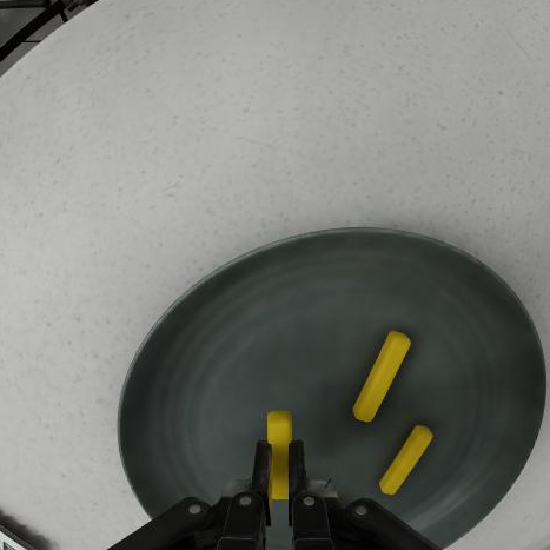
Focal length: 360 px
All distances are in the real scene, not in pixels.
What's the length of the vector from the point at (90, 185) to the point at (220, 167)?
Roughly 70 mm.
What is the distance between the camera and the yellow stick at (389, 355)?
Close to 169 mm.
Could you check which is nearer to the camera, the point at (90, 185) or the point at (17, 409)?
The point at (90, 185), it seems.
